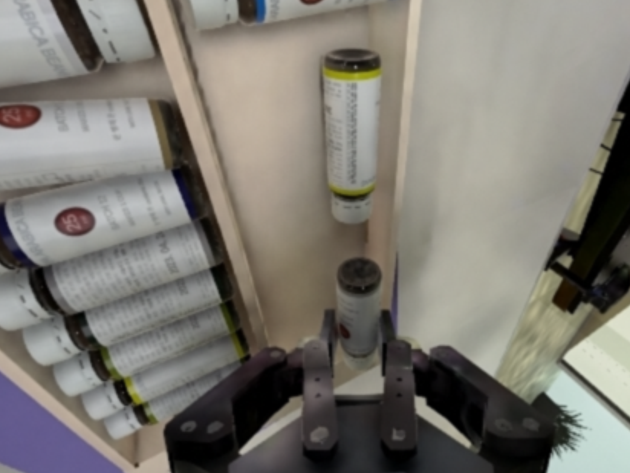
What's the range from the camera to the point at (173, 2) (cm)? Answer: Its depth is about 12.5 centimeters.
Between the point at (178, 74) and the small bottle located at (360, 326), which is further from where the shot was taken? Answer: The small bottle located at (360, 326) sits farther back.
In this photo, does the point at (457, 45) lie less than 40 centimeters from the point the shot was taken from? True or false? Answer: true
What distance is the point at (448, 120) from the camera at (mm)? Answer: 208 millimeters or so.
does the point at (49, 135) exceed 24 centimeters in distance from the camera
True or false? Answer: false
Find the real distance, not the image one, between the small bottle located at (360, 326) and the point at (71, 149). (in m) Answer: 0.142 meters or so.
